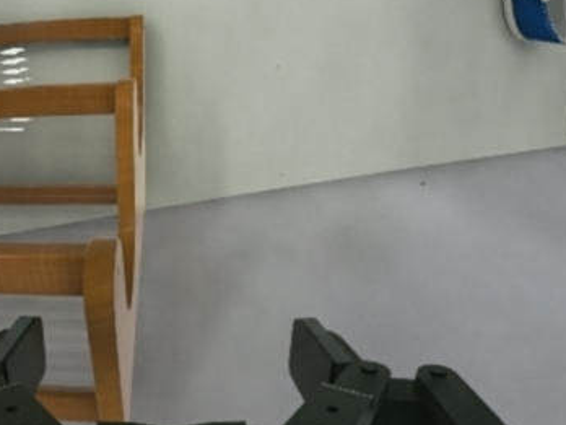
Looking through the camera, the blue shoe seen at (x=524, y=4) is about 16.4 inches away.
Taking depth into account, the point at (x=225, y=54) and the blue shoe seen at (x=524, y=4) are 13.6 inches apart.
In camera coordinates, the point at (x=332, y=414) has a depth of 3.1 inches.
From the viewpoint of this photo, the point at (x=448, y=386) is 4.0 inches away.
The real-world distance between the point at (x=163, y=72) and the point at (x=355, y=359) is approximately 14.0 inches.
